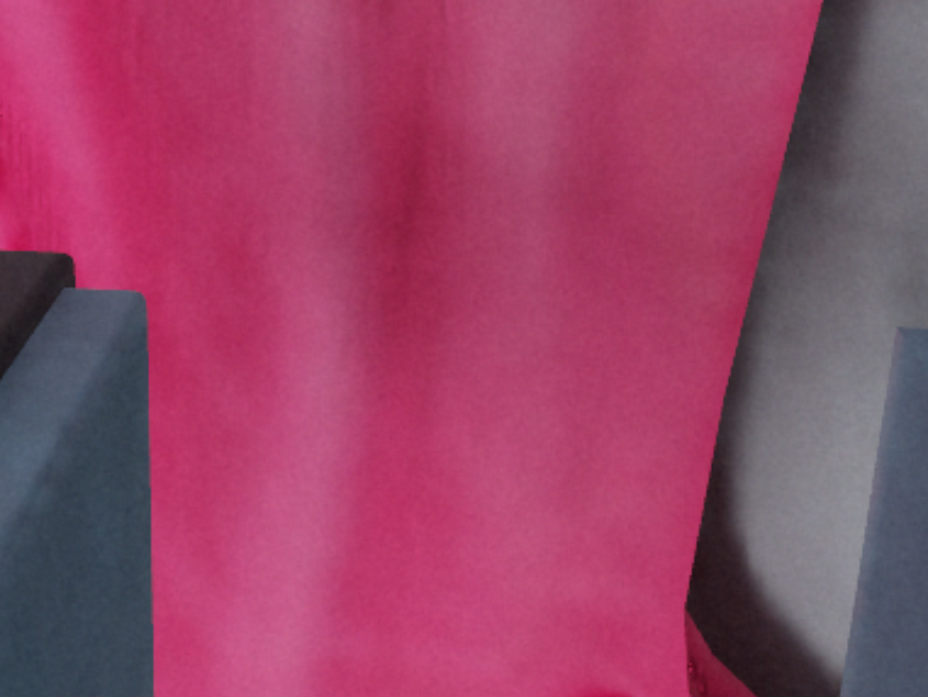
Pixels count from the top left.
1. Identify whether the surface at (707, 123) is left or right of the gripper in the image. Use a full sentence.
To bring the tool in line with the surface at (707, 123), nudge it right.
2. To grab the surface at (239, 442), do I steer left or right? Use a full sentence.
Aligning the TCP with the surface at (239, 442) requires a shift to the left.
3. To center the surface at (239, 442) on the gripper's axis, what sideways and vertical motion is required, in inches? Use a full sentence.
To center the surface at (239, 442) on the tool axis, the gripper moves 0.7 inches left and 0.6 inches down.
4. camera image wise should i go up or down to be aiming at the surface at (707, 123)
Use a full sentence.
Judging by the wrist camera, the tool tip reaches alignment with the surface at (707, 123) by moving up.
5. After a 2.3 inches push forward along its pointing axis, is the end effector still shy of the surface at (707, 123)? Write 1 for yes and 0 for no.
0
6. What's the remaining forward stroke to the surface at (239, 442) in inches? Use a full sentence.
The forward distance from the fingertips along the tool axis to the surface at (239, 442) is 2.2 inches.
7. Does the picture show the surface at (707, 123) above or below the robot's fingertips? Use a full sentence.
The surface at (707, 123) appears above the robot's fingertips in the picture.
